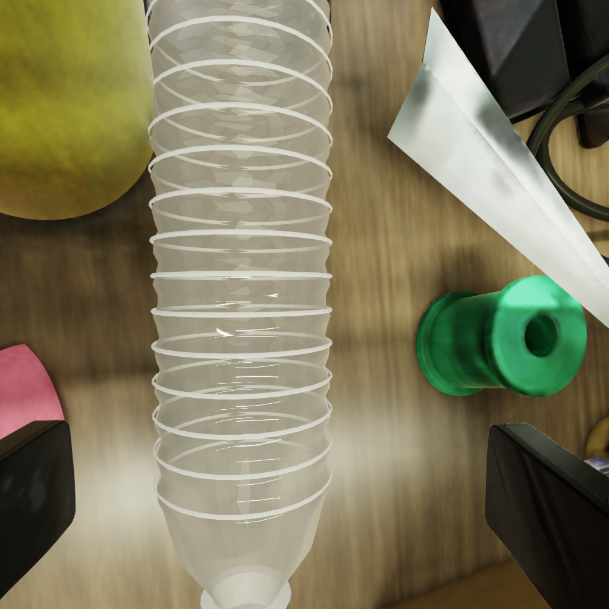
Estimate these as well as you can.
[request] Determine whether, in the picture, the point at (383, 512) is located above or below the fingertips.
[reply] below
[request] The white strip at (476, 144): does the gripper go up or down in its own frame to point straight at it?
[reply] up
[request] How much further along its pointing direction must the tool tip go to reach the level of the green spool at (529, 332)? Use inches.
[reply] 3.4 inches
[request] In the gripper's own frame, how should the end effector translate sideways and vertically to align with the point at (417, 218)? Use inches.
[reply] 2.3 inches to the right and 2.4 inches up
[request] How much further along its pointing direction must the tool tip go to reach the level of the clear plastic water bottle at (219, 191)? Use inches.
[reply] 0.9 inches
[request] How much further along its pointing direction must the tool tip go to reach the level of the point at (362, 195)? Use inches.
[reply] 3.9 inches
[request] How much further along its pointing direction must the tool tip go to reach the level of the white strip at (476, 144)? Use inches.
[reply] 2.3 inches
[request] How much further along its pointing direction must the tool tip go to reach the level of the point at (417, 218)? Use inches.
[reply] 4.1 inches
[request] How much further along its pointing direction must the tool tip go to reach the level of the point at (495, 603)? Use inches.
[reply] 3.2 inches
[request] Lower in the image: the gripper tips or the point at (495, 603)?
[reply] the point at (495, 603)
